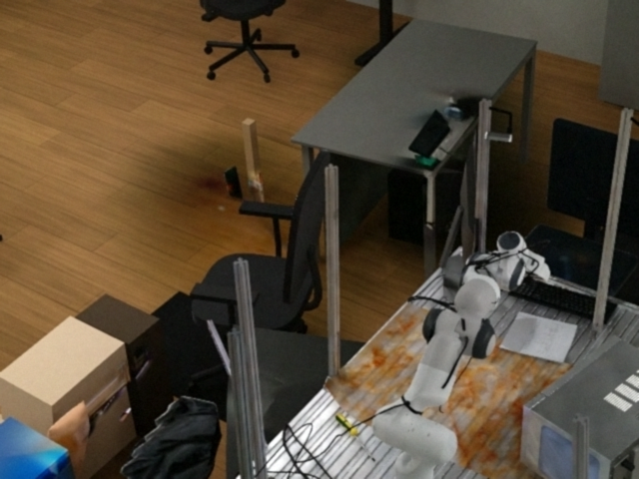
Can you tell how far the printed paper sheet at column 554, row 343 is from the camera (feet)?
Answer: 13.1 feet.
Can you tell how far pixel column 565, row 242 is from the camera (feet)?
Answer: 16.0 feet.
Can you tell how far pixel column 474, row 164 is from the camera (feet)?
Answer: 13.4 feet.
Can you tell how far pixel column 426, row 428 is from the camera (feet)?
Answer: 10.3 feet.
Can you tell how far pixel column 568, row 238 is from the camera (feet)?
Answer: 16.1 feet.
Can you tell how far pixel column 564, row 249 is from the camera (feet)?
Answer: 15.9 feet.
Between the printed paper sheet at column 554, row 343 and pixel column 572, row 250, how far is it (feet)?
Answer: 3.1 feet.
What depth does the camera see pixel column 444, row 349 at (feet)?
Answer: 10.4 feet.
